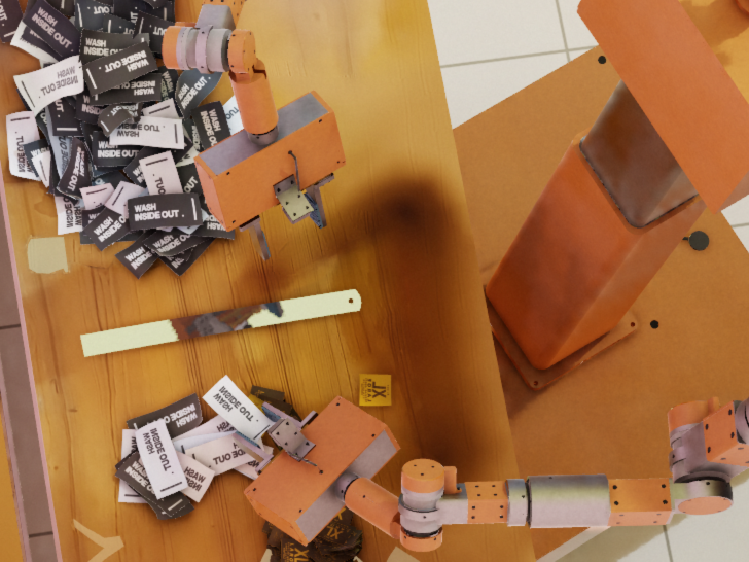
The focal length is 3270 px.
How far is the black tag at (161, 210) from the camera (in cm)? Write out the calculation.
Physical span ≈ 8.6 cm
Edge pixels: (127, 213), (200, 208)
Span in pixels = √((200 − 127)² + (213 − 208)²) = 73 px
Depth = focal length × physical span ÷ span in pixels = 3270 × 8.6 ÷ 73 = 385.2 cm
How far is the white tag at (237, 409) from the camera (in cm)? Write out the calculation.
Physical span ≈ 8.2 cm
Edge pixels: (213, 386), (263, 434)
Span in pixels = √((263 − 213)² + (434 − 386)²) = 69 px
Depth = focal length × physical span ÷ span in pixels = 3270 × 8.2 ÷ 69 = 388.6 cm
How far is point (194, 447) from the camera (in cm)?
380.5
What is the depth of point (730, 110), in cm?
328.9
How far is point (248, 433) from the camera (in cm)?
375.7
